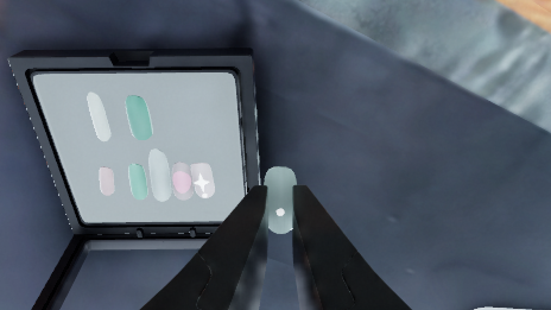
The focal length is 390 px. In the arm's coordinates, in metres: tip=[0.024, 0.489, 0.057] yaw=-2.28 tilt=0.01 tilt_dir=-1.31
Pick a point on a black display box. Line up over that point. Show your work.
Black display box: pixel (113, 238)
Where the gripper would land: (280, 109)
Gap right in the picture ~ -0.082 m
Gap up in the picture ~ -0.063 m
Picture right, in the arm's axes = (cos(yaw), sin(yaw)) = (cos(-2.28), sin(-2.28)) = (-0.651, -0.759)
Picture up, in the arm's axes = (-sin(yaw), cos(yaw)) = (0.759, -0.651)
Move = gap right * picture right + gap up * picture up = -0.082 * (-0.651, -0.759) + (-0.063) * (0.759, -0.651) = (0.006, 0.103) m
New position = tip + move = (0.024, 0.489) + (0.006, 0.103) = (0.030, 0.592) m
Distance to move = sqrt(0.006**2 + 0.103**2) = 0.103 m
Lined up before the move (within 0.02 m)? 0.103 >= 0.02, so no
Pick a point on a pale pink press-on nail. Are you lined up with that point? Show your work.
Pale pink press-on nail: pixel (202, 178)
Where the gripper would land: (280, 109)
Gap right in the picture ~ -0.035 m
Gap up in the picture ~ -0.027 m
Picture right, in the arm's axes = (cos(yaw), sin(yaw)) = (cos(-2.28), sin(-2.28)) = (-0.651, -0.759)
Picture up, in the arm's axes = (-sin(yaw), cos(yaw)) = (0.759, -0.651)
Move = gap right * picture right + gap up * picture up = -0.035 * (-0.651, -0.759) + (-0.027) * (0.759, -0.651) = (0.002, 0.044) m
New position = tip + move = (0.024, 0.489) + (0.002, 0.044) = (0.026, 0.533) m
Distance to move = sqrt(0.002**2 + 0.044**2) = 0.044 m
Lined up (within 0.02 m)? 0.044 >= 0.02, so no
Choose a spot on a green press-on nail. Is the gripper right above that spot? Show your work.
Green press-on nail: pixel (134, 171)
Where the gripper would land: (280, 109)
Gap right in the picture ~ -0.064 m
Gap up in the picture ~ -0.024 m
Picture right, in the arm's axes = (cos(yaw), sin(yaw)) = (cos(-2.28), sin(-2.28)) = (-0.651, -0.759)
Picture up, in the arm's axes = (-sin(yaw), cos(yaw)) = (0.759, -0.651)
Move = gap right * picture right + gap up * picture up = -0.064 * (-0.651, -0.759) + (-0.024) * (0.759, -0.651) = (0.023, 0.064) m
New position = tip + move = (0.024, 0.489) + (0.023, 0.064) = (0.047, 0.553) m
Distance to move = sqrt(0.023**2 + 0.064**2) = 0.068 m
Lined up (within 0.02 m)? 0.068 >= 0.02, so no
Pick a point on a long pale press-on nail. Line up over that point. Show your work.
Long pale press-on nail: pixel (160, 193)
Where the gripper would land: (280, 109)
Gap right in the picture ~ -0.054 m
Gap up in the picture ~ -0.036 m
Picture right, in the arm's axes = (cos(yaw), sin(yaw)) = (cos(-2.28), sin(-2.28)) = (-0.651, -0.759)
Picture up, in the arm's axes = (-sin(yaw), cos(yaw)) = (0.759, -0.651)
Move = gap right * picture right + gap up * picture up = -0.054 * (-0.651, -0.759) + (-0.036) * (0.759, -0.651) = (0.008, 0.064) m
New position = tip + move = (0.024, 0.489) + (0.008, 0.064) = (0.032, 0.553) m
Distance to move = sqrt(0.008**2 + 0.064**2) = 0.064 m
Lined up before the move (within 0.02 m)? 0.064 >= 0.02, so no
